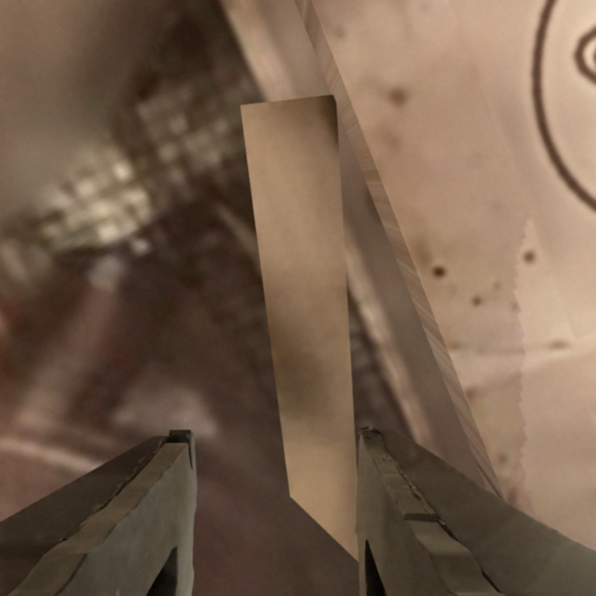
Q: How far would I have to move to get from point 520,164 to the flat tan strip at pixel 318,407 in a straight line in cm? Return JSON.
A: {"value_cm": 4.0}
Q: In this picture, how far from the camera is point 291,146 in cm? Return JSON.
A: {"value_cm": 7.9}
Q: Tell me how far into the scene point 580,15 sits, measured from the camera. I need it in cm. Return JSON.
A: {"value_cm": 6.5}
Q: What depth does the camera see the flat tan strip at pixel 318,407 at in cm? Return JSON.
A: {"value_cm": 8.5}
Q: checking depth order, point 396,12 or point 341,457 nearer the camera? Return JSON.
A: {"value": "point 396,12"}
Q: Compute the depth of point 536,163 in camera coordinates. I need it in cm. Return JSON.
A: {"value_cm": 6.8}
Q: what is distance of point 520,164 to the camera
I need it in cm. Return JSON.
A: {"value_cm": 6.8}
Q: distance camera point 590,2
I need it in cm. Return JSON.
A: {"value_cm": 6.5}
